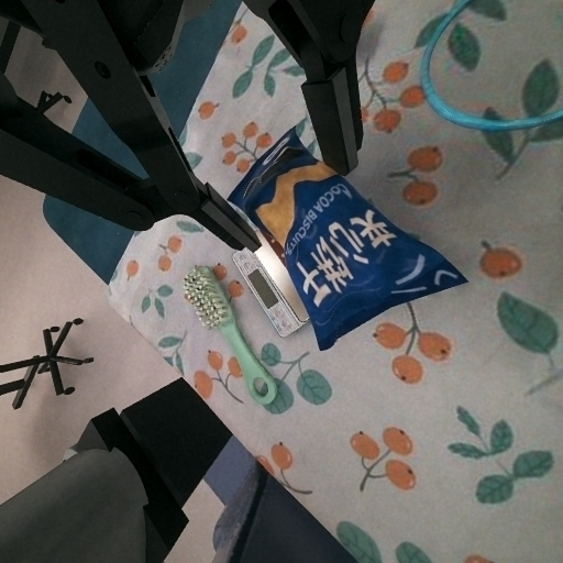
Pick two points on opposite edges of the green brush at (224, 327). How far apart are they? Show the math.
Actual size ≈ 15.5 cm
Edge pixels: (192, 271), (267, 403)
Size in pixels = √((267 − 192)² + (403 − 271)²) = 152 px
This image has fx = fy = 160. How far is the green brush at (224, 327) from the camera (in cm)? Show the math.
Distance from the camera = focal length × actual size ÷ size in pixels = 160 × 15.5 ÷ 152 = 16.3 cm
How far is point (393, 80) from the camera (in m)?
0.151
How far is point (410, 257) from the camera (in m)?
0.069
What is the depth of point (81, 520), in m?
0.152
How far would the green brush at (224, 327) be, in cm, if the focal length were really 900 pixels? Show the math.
Distance from the camera = focal length × actual size ÷ size in pixels = 900 × 15.5 ÷ 152 = 91.8 cm
